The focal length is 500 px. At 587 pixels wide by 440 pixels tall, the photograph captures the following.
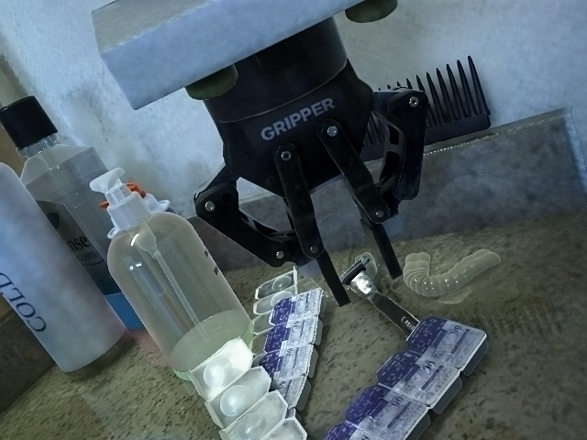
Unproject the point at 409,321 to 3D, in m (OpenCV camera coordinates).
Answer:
(0.077, 0.067, 0.328)

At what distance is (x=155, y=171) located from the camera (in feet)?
1.908

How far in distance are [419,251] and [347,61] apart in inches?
8.78

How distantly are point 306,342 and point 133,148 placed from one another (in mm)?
340

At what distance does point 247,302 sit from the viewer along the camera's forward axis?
48.8 centimetres

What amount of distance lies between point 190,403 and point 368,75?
296 mm

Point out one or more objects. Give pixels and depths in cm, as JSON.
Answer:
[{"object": "cylindrical container", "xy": [72, 344], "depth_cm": 48.3}, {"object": "black comb", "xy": [475, 117], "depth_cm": 37.8}, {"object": "razor", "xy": [399, 315], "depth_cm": 33.9}, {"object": "clear blister strip", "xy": [220, 384], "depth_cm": 34.8}, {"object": "clear soap bottle", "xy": [159, 252], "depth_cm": 36.3}]

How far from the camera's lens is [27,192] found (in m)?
0.476

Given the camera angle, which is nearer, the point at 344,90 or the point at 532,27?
the point at 344,90

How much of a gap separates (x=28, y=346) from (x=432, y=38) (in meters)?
0.518

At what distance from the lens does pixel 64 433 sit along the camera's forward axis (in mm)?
425

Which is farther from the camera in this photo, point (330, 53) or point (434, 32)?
point (434, 32)

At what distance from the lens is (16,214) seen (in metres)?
0.452

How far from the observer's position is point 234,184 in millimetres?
260

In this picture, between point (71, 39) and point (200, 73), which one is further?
point (71, 39)

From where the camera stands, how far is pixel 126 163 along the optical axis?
59.7 centimetres

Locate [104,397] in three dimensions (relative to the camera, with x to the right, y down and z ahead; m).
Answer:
(-0.171, 0.161, 0.449)

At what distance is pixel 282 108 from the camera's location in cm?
24.6
